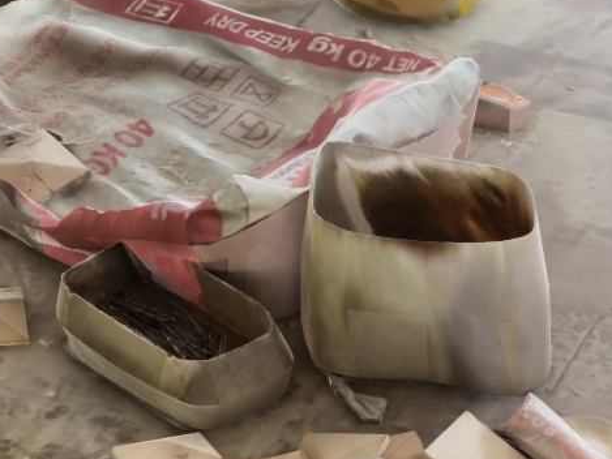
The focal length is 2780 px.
more remote of point (358, 157) and point (454, 48): point (454, 48)
point (176, 191) ↔ point (454, 48) distance (m): 0.34
estimated 3D distance, point (360, 381) to point (154, 128) (m): 0.38
3D dist point (358, 157) to point (445, 172) (m): 0.07
